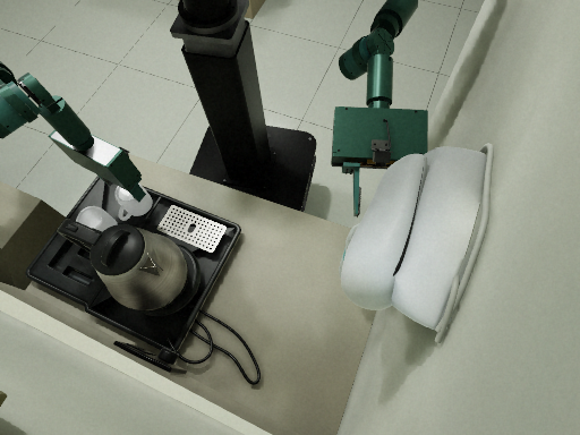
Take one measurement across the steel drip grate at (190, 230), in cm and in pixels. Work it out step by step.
Actual size: about 7.0 cm
Edges: (186, 242), (197, 215)
Size in the image = sqrt((197 - 186)^2 + (242 - 215)^2) = 29 px
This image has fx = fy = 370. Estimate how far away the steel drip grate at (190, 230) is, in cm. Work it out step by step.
Distance from the camera = focal length * actual size / size in the image = 370 * 7.0 / 29 = 89.3 cm
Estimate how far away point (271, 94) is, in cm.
211.6
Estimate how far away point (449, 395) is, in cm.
22.3
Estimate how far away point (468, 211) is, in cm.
28.1
